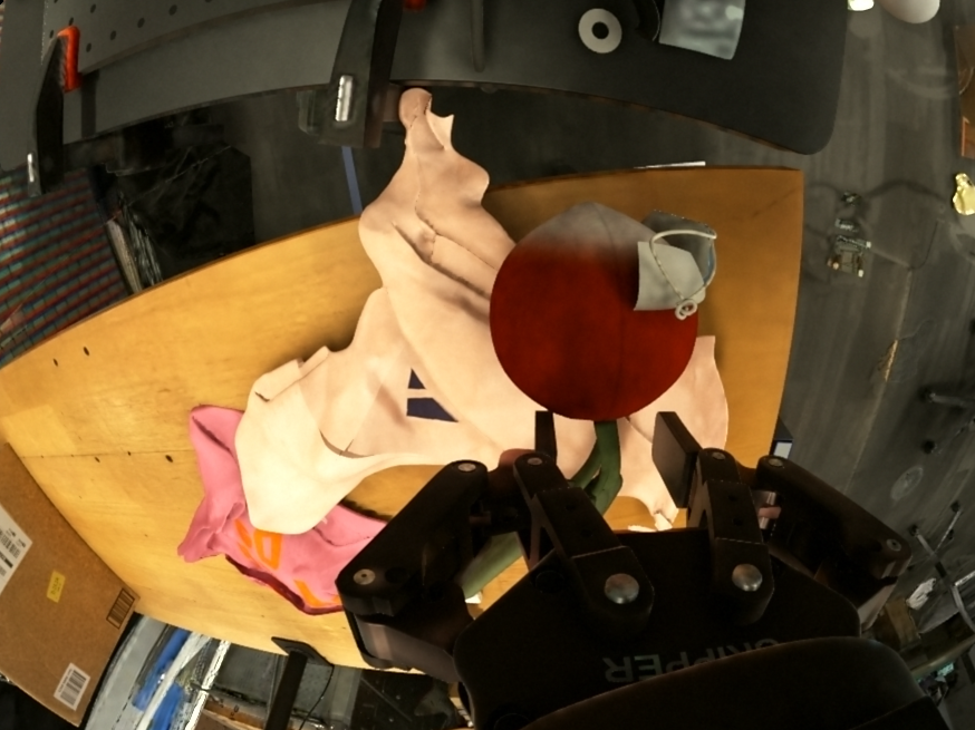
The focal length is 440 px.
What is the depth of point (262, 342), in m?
0.25
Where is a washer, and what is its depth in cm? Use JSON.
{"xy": [611, 19], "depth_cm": 13.6}
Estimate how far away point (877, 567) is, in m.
0.07
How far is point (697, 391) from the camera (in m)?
0.21
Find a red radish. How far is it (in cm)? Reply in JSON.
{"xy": [605, 310], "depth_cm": 12.2}
